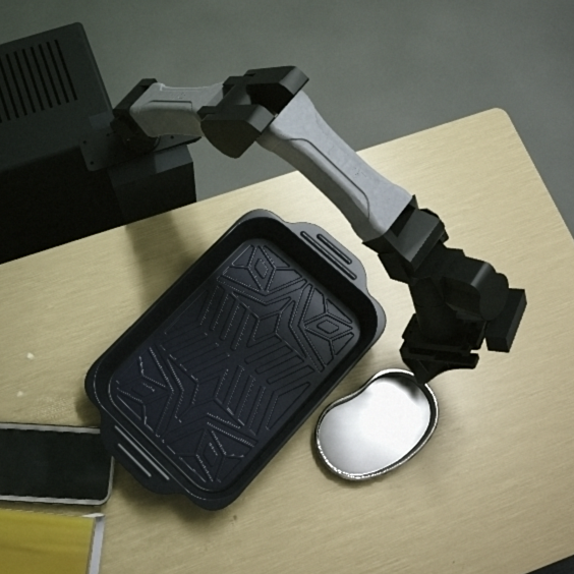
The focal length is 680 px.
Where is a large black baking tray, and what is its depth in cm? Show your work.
Position in the image: (298, 314)
Opposite edges: (126, 469), (347, 248)
Size in the image = sqrt((347 - 126)**2 + (469 - 248)**2) = 313 px
Actual size ~ 45.7 cm
Depth = focal length * actual size / size in the image = 680 * 45.7 / 313 = 99.3 cm
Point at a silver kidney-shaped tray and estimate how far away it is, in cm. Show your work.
Position in the image: (371, 440)
Opposite edges: (323, 462), (433, 390)
Size in the image = sqrt((433 - 323)**2 + (462 - 390)**2) = 131 px
Actual size ~ 19.6 cm
Depth = focal length * actual size / size in the image = 680 * 19.6 / 131 = 101.7 cm
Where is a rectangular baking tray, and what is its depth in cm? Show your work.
Position in the image: (52, 450)
Opposite edges: (34, 503), (38, 423)
Size in the image = sqrt((38 - 34)**2 + (503 - 423)**2) = 80 px
Actual size ~ 11.2 cm
Depth = focal length * actual size / size in the image = 680 * 11.2 / 80 = 95.2 cm
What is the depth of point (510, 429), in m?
1.029
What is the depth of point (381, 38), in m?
2.092
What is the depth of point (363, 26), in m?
2.102
